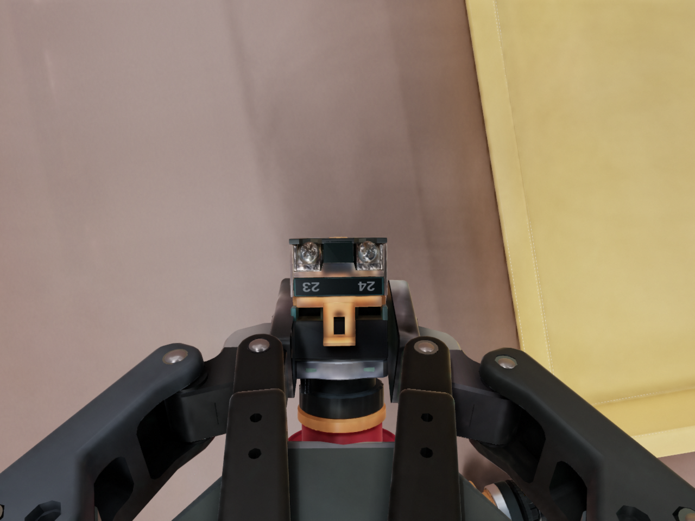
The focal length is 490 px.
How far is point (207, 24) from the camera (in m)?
0.284
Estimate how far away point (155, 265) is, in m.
0.293
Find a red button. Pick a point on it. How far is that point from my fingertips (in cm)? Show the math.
Where the fingertips would meet: pixel (340, 300), depth ≈ 17.1 cm
Red button: pixel (347, 315), depth ≈ 14.2 cm
Forward = object depth - fingertip depth = 14.2 - 17.1 = -2.9 cm
Right of the fingertips ≈ 0.2 cm
Down from the fingertips ≈ 0.2 cm
Distance = sqrt(forward^2 + right^2 + down^2) = sqrt((-2.9)^2 + 0.2^2 + 0.2^2) = 2.9 cm
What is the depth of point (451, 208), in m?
0.290
